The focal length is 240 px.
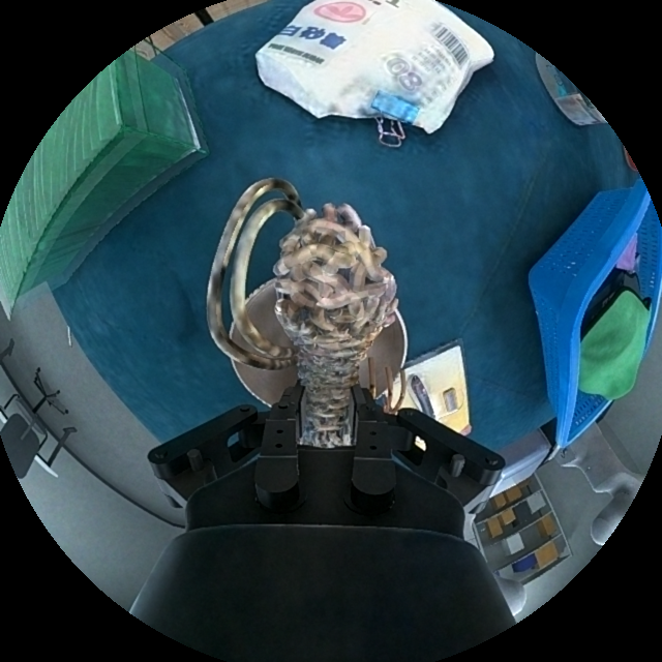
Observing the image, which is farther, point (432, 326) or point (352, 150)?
point (432, 326)

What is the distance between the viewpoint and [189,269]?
0.565 feet

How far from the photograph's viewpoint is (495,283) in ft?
0.626

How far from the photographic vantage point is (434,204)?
156 millimetres

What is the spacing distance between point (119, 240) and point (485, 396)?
461 mm

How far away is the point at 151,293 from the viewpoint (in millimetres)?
179

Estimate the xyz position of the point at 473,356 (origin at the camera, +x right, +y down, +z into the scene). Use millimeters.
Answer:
(159, 28, 233)

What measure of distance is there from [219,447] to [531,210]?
29.8 cm

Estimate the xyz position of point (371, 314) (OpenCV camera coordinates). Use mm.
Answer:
(14, -5, 80)

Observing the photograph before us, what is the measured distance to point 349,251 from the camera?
2.58 inches

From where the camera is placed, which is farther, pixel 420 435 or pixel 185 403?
pixel 185 403

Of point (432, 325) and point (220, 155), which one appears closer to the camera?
point (220, 155)

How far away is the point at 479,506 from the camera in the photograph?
0.200ft

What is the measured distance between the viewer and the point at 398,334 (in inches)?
6.08

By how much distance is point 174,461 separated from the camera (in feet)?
0.205

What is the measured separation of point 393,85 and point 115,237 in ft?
0.853

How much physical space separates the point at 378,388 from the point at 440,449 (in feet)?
0.314
